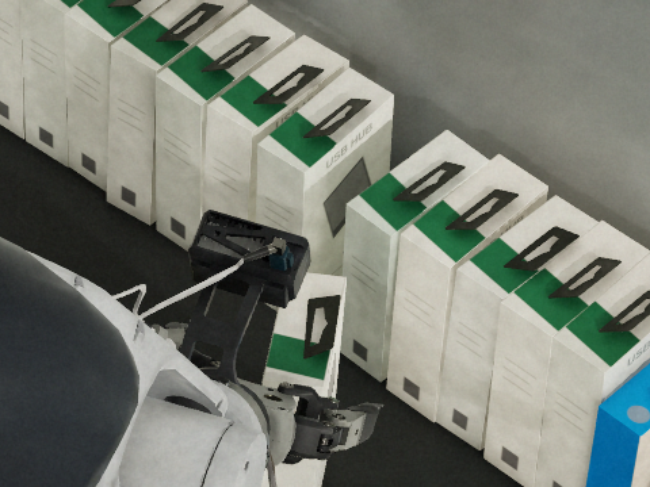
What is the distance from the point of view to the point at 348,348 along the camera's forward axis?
238.2 centimetres

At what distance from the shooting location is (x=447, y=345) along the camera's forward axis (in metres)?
2.294

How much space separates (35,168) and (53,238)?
2.92 inches

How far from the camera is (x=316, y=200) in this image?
2.333 metres

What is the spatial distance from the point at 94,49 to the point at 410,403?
33.8cm

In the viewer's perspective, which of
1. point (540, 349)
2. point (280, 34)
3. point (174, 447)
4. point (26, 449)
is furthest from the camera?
point (280, 34)

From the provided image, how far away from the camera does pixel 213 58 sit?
2.372 metres

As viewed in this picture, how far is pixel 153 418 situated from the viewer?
6.158ft

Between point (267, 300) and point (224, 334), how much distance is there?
4.3 centimetres

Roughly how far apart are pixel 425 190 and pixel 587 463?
0.213 m

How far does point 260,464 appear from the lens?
6.212ft

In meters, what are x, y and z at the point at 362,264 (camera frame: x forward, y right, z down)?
(2.306, 0.025, 0.014)

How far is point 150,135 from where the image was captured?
2.408 meters

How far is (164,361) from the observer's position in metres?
1.862

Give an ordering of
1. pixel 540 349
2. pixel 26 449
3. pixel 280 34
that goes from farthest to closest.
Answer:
pixel 280 34, pixel 540 349, pixel 26 449

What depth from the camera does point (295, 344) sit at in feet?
7.171

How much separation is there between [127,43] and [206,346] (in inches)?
8.72

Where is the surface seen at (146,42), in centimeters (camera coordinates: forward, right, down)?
(238.0, -12.6, -14.2)

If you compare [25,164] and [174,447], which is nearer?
[174,447]

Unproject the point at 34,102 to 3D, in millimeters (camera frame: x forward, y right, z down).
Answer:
(2491, -214, -104)

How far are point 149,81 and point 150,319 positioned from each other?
17.2 centimetres

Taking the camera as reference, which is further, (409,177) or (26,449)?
(409,177)

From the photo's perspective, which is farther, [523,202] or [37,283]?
[523,202]
